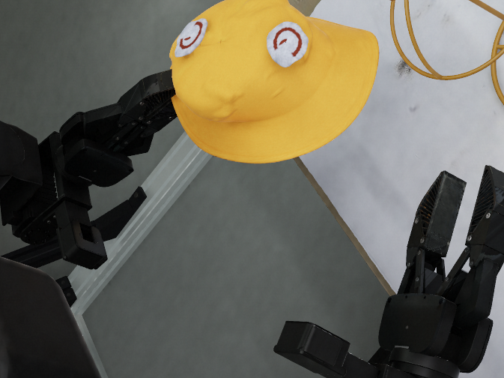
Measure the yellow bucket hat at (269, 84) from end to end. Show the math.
True size ≈ 19.5 cm
Opposite edges: (172, 45), (355, 119)
Size in pixels = √((355 − 172)² + (119 − 45)²) = 197 px
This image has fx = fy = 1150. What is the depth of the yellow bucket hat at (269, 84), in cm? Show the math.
Depth = focal length × true size / size in pixels = 1150 × 19.5 / 197 = 113.8 cm
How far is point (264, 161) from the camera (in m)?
1.133
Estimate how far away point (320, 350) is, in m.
0.849
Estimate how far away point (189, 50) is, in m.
1.130
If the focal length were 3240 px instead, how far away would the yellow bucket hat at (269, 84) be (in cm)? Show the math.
Depth = focal length × true size / size in pixels = 3240 × 19.5 / 197 = 320.7 cm
